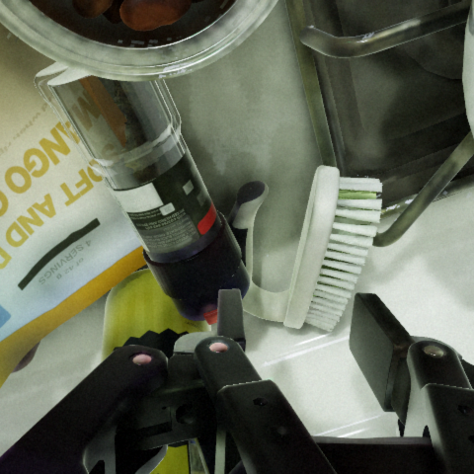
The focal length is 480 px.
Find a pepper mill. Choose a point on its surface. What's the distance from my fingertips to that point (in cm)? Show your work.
Where the fingertips would meet: at (293, 316), depth ≈ 16.8 cm
Pepper mill: at (144, 173), depth ≈ 17.9 cm
Ahead = object depth - fingertip depth = 17.9 - 16.8 = 1.1 cm
Right of the fingertips ≈ -5.3 cm
Down from the fingertips ≈ -5.1 cm
Total distance = √(ahead² + right² + down²) = √(1.1² + (-5.3)² + (-5.1)²) = 7.4 cm
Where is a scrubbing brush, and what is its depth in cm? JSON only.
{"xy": [333, 195], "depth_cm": 20.7}
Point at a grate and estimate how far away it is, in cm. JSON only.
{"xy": [323, 41], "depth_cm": 17.7}
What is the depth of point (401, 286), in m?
0.29
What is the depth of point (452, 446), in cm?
8.2
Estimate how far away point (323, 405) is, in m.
0.27
